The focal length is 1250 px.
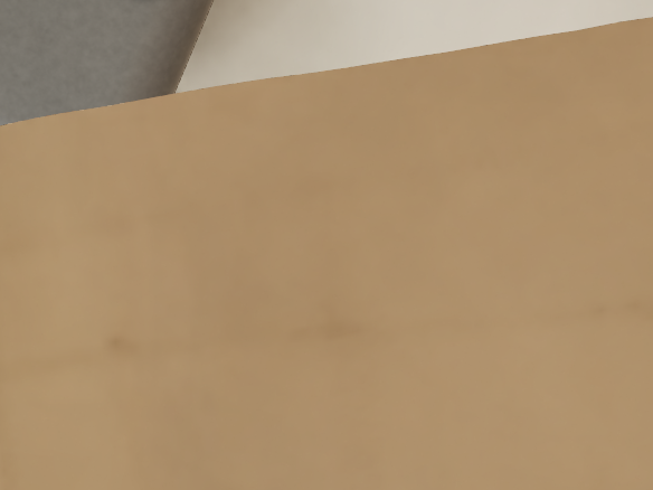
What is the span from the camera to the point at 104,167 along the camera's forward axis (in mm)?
115

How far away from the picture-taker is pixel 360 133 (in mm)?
116

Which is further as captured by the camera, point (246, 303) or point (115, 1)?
point (115, 1)

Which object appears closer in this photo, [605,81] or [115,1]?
[605,81]

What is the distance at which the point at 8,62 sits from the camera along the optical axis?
750 millimetres

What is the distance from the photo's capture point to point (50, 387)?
0.398 ft

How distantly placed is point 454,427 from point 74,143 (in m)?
0.047

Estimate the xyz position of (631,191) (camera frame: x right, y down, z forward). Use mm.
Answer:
(30, -5, 121)

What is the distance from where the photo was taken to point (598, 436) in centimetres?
12.9

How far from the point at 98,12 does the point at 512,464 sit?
0.658 m

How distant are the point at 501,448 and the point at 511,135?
0.033 m

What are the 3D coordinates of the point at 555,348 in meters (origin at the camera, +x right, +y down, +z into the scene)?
(0.023, 0.011, 0.126)

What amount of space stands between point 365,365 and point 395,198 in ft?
0.057

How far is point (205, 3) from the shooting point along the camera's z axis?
0.776 metres

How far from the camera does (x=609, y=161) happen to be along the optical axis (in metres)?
0.120

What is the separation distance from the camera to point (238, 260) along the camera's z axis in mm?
119

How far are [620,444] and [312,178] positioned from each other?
4.4 cm

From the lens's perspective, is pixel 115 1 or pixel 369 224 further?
pixel 115 1

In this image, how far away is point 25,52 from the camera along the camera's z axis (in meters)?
0.750

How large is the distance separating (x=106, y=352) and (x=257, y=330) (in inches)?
0.57

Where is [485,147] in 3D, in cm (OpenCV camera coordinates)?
(1.5, -0.9, 11.8)
